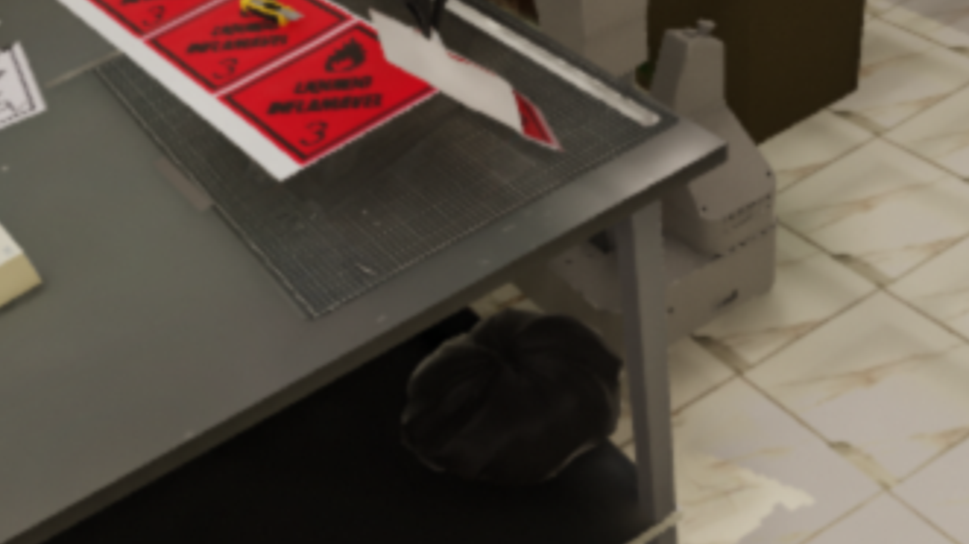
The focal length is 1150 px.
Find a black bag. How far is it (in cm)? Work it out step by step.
Location: (496, 408)
Edge pixels: (410, 381), (620, 411)
Size in the image = √((620 - 410)² + (411 - 381)²) = 212 px
Physical size ≈ 41.0 cm
Distance = focal length · physical size / size in the image = 1150 · 41.0 / 212 = 222.4 cm
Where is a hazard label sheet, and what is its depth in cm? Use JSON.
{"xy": [472, 95], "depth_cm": 150.0}
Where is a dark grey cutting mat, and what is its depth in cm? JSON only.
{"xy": [343, 217], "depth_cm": 161.2}
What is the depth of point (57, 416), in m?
1.459
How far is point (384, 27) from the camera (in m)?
1.594
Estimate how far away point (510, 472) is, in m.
2.144
